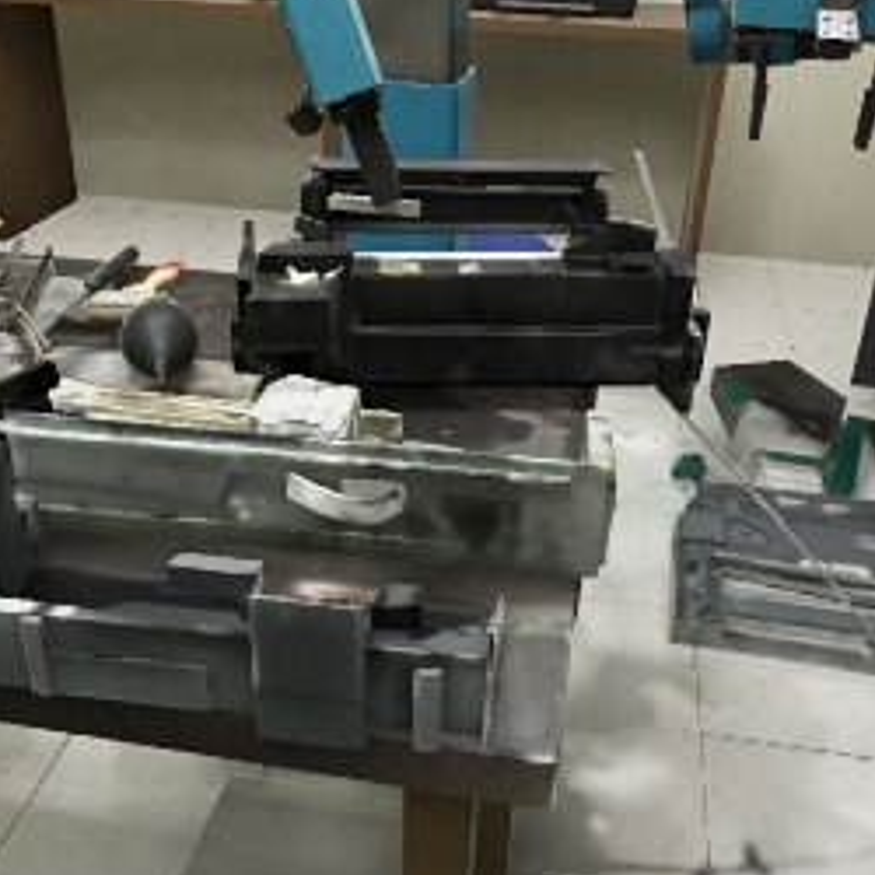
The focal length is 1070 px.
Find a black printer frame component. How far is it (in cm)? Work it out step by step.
Location: (631, 292)
Edge pixels: (238, 256), (699, 291)
Size in pixels = sqrt((699 - 238)^2 + (291 - 256)^2) = 462 px
Real size: about 34.8 cm
Depth = focal length * real size / size in pixels = 1070 * 34.8 / 462 = 80.6 cm
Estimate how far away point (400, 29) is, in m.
1.24
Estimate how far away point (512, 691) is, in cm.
53.8
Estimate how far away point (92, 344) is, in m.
0.89
